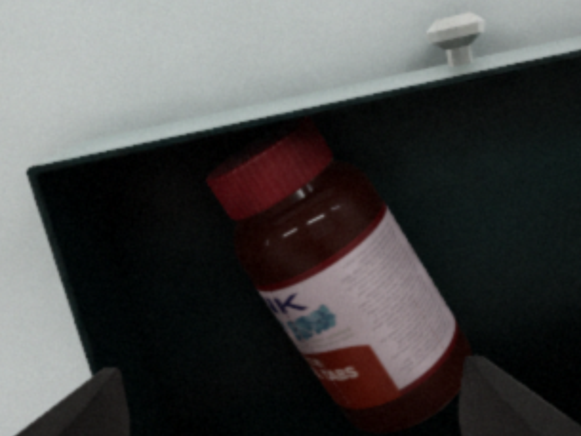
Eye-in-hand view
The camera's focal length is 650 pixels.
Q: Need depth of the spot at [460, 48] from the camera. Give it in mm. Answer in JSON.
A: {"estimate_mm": 187}
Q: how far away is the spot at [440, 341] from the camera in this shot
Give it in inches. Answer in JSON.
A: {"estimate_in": 7.2}
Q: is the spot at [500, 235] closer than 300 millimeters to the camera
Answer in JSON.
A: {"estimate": true}
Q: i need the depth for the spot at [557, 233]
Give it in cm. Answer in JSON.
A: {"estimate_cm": 22.2}
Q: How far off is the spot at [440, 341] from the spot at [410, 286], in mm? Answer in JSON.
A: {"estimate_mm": 19}
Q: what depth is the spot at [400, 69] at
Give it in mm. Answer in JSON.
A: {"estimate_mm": 210}
